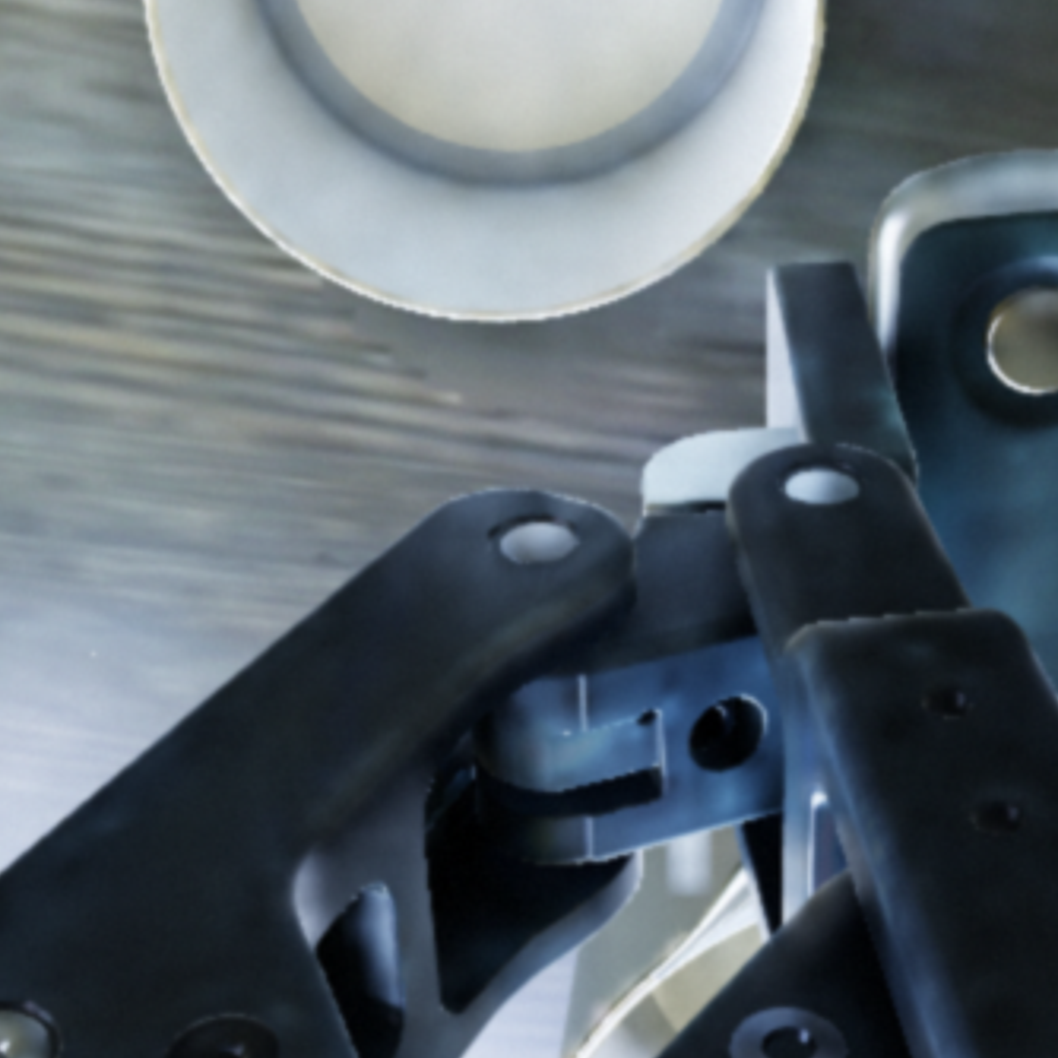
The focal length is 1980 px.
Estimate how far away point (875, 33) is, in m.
0.245
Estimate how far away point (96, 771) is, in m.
0.302
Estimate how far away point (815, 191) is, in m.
0.255
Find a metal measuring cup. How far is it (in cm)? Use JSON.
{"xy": [384, 45], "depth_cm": 24.6}
